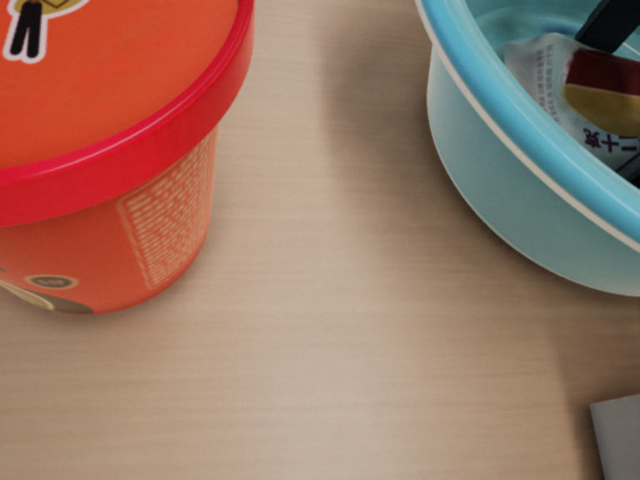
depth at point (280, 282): 20.2 cm
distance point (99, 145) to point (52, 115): 1.4 cm
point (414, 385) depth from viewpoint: 19.3 cm
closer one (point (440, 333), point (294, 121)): point (440, 333)
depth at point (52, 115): 9.3 cm
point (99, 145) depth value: 8.8 cm
